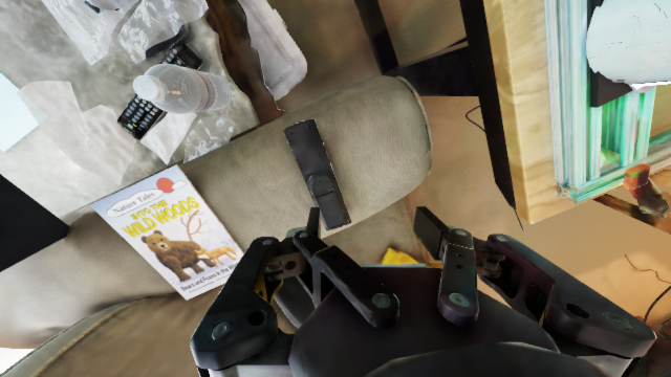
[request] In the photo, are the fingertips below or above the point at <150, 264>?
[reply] Above.
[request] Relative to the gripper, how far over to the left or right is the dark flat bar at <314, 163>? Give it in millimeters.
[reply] 52 to the left
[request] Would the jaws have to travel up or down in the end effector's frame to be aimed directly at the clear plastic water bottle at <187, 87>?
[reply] up
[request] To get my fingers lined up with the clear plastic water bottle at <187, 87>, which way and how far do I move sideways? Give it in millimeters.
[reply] 211 to the left
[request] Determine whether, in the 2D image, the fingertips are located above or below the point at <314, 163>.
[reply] Below.
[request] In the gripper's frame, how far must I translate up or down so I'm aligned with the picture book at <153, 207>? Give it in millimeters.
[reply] 70 down
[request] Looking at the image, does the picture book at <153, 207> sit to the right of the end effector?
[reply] No.
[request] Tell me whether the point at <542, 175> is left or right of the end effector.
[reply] right
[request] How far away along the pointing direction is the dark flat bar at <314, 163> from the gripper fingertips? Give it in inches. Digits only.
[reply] 6.9
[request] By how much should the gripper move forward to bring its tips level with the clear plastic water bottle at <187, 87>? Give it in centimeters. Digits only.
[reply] 15.9
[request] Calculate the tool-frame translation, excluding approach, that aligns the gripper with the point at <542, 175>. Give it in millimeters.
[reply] 353 to the right, 30 down
